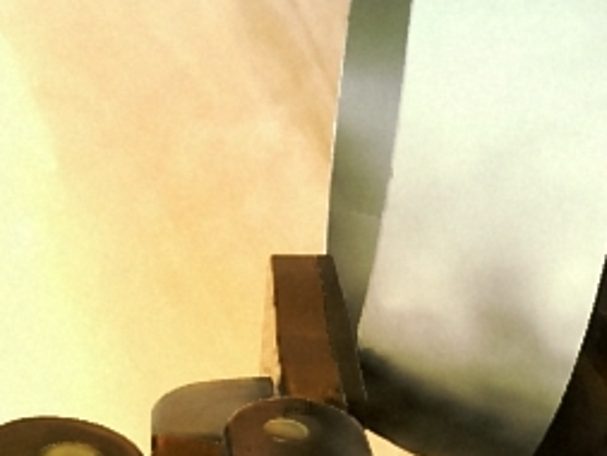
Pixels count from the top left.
viewer distance to the point at x=34, y=1 ... 37.3 cm
spatial distance the ring at x=464, y=123 to the point at x=435, y=15 ... 1.0 cm
direct distance the point at x=584, y=34–the point at x=118, y=346 ... 25.0 cm
farther from viewpoint the point at x=118, y=346 vs the point at x=565, y=212 ... the point at x=118, y=346
Euclidean the point at x=147, y=243–the point at x=135, y=135 ... 2.5 cm
depth order the point at x=135, y=135 vs the ring at x=464, y=123 - farther ... the point at x=135, y=135
larger camera distance the point at x=147, y=243 or the point at x=435, y=15 ... the point at x=147, y=243
depth of the point at x=584, y=34 ... 13.0 cm
